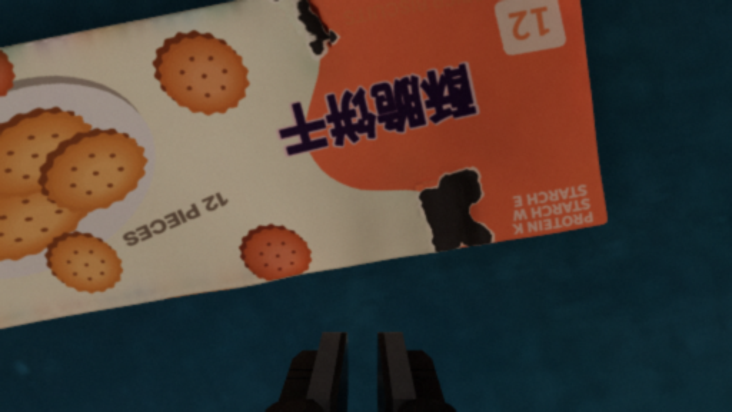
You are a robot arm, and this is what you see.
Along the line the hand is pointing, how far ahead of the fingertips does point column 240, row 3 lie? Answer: about 4 cm
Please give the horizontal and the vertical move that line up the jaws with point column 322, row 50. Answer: 1 cm left and 9 cm up
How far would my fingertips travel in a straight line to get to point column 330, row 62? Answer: about 9 cm
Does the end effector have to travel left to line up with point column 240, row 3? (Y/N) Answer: Y
